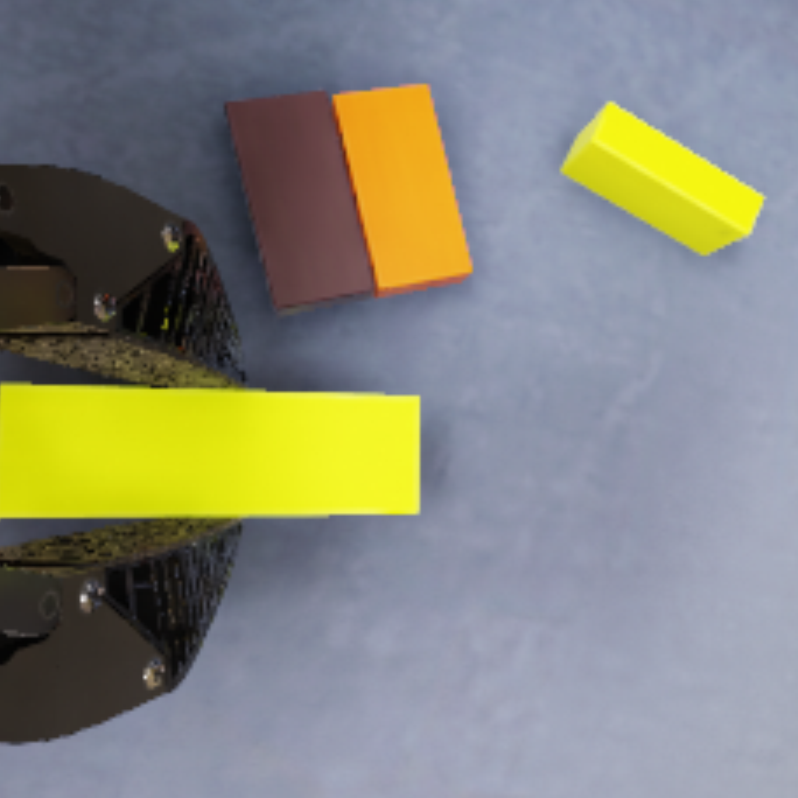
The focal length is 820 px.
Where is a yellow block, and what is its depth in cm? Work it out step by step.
Location: (712, 218)
Opposite edges: (579, 133), (748, 233)
Size in pixels = √((748 - 579)² + (233 - 133)²) = 196 px
Actual size ≈ 6.0 cm
Depth = focal length · actual size / size in pixels = 820 · 6.0 / 196 = 25.1 cm
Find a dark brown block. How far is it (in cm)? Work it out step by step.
Location: (320, 260)
Opposite edges: (273, 94), (326, 307)
Size in pixels = √((326 - 273)² + (307 - 94)²) = 219 px
Actual size ≈ 6.1 cm
Depth = focal length · actual size / size in pixels = 820 · 6.1 / 219 = 22.8 cm
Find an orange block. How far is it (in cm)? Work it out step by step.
Location: (418, 201)
Opposite edges: (378, 91), (426, 290)
Size in pixels = √((426 - 378)² + (290 - 91)²) = 205 px
Actual size ≈ 5.9 cm
Depth = focal length · actual size / size in pixels = 820 · 5.9 / 205 = 23.6 cm
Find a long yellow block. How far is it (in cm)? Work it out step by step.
Location: (155, 446)
Opposite edges: (206, 389), (206, 514)
Size in pixels = 514 - 389 = 125 px
Actual size ≈ 2.8 cm
Depth = focal length · actual size / size in pixels = 820 · 2.8 / 125 = 18.4 cm
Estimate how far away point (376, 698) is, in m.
0.240
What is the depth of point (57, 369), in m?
0.222
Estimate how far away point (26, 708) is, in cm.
11.0
